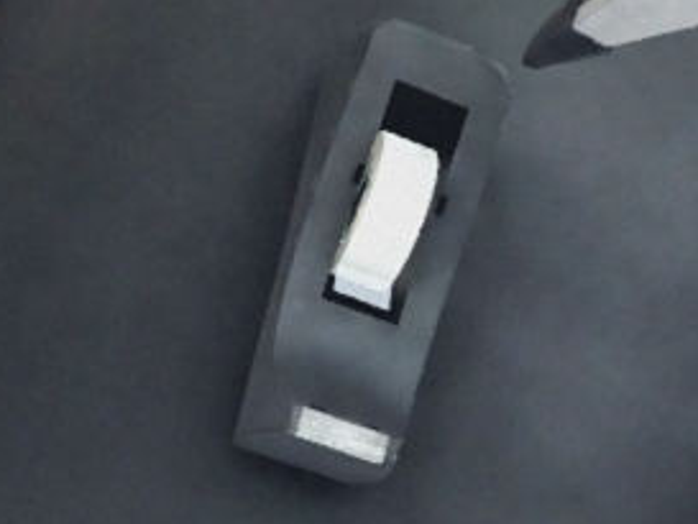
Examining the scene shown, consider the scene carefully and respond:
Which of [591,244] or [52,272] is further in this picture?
[591,244]

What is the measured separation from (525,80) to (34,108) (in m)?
0.191

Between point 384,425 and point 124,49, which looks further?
point 124,49

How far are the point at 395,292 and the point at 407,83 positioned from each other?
0.231 ft

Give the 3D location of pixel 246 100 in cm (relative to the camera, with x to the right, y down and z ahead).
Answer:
(-3.7, -5.9, 44.5)

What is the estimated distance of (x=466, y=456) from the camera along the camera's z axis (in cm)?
42.3

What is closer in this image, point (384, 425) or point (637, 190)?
point (384, 425)

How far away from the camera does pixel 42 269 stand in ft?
1.317

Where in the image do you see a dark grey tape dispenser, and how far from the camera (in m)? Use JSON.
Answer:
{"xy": [315, 410], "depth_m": 0.347}

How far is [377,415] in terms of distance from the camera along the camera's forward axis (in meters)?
0.364

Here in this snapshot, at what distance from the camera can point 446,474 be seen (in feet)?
1.372

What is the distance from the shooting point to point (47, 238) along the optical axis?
15.96 inches

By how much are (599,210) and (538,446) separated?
101mm

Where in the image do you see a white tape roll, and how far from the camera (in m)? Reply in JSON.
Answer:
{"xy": [364, 264], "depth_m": 0.382}

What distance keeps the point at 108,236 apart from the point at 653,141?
226 millimetres

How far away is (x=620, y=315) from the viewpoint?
46.1 centimetres

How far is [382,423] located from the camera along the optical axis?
361 mm

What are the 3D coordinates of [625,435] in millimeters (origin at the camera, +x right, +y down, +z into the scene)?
(103, 65, 444)

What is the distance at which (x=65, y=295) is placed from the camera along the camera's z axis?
1.315ft
